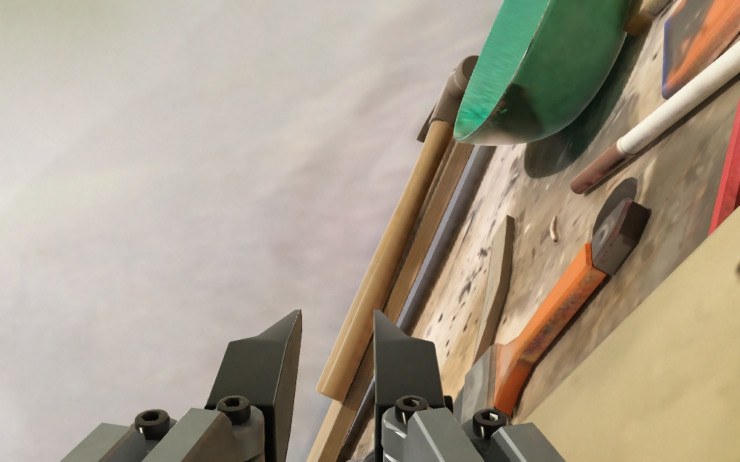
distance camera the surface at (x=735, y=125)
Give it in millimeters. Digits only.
316
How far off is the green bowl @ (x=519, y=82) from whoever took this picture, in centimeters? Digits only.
49
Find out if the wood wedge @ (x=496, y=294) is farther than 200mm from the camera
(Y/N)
Y
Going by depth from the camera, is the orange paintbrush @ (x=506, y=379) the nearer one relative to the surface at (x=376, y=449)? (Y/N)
N
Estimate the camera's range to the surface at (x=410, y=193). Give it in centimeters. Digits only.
72
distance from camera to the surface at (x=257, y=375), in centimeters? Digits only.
16
